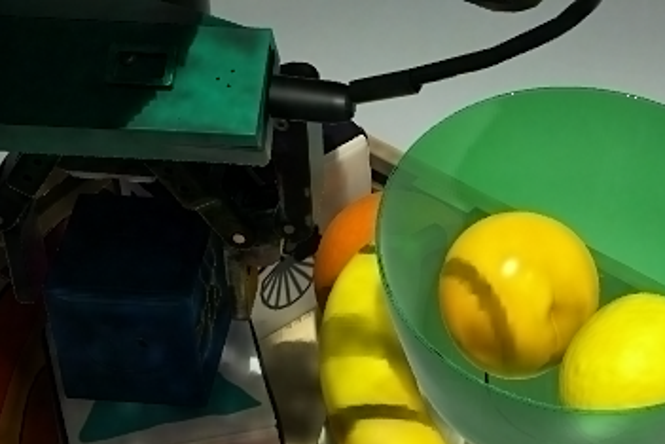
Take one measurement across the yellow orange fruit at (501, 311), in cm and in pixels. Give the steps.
Actual span ≈ 6.1 cm
Edges: (468, 360), (562, 224)
Span in pixels = sqrt((562 - 468)^2 + (360 - 224)^2) = 165 px
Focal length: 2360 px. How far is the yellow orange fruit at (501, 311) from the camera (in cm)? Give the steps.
Distance from the camera = focal length * actual span / span in pixels = 2360 * 6.1 / 165 = 87.2 cm
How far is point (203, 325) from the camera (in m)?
0.865
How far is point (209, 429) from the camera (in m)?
0.860
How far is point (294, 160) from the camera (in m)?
0.790
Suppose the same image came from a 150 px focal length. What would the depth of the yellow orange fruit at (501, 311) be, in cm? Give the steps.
Distance from the camera = focal length * actual span / span in pixels = 150 * 6.1 / 165 = 5.5 cm
